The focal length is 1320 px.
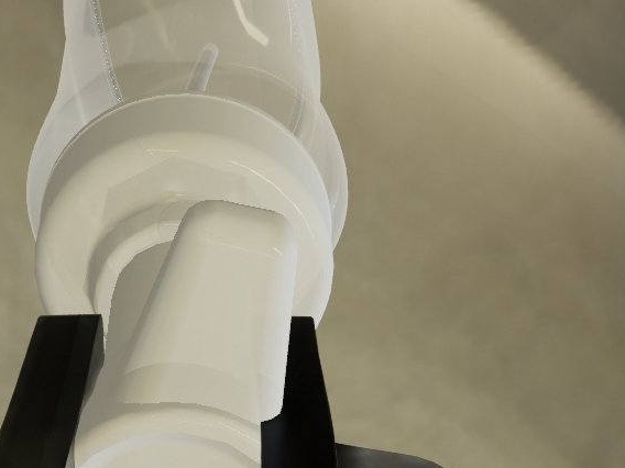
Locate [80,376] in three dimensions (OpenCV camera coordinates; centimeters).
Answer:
(-2.3, 1.4, 13.3)

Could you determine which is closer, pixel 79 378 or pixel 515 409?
pixel 79 378

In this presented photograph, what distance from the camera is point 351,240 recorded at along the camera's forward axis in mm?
375

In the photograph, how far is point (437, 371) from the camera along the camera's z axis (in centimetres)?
39.7

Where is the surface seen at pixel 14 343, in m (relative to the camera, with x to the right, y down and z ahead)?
(-0.086, 0.032, 0.381)

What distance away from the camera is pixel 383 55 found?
35.1 cm

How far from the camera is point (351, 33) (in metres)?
0.348

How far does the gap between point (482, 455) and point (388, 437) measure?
30mm

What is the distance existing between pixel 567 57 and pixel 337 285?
0.295 ft

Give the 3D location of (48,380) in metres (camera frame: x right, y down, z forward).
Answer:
(-0.027, 0.015, 0.133)

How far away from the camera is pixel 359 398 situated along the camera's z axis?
401 mm

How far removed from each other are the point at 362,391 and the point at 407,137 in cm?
8.3

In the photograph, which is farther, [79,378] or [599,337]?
[599,337]

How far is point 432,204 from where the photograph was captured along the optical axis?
1.219 ft

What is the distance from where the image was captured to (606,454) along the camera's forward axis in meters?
0.413

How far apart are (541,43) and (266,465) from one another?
253mm

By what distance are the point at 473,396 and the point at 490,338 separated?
0.81 inches

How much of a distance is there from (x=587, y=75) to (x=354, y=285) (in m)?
0.087

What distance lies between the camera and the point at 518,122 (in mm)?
362

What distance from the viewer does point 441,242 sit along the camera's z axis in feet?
1.237
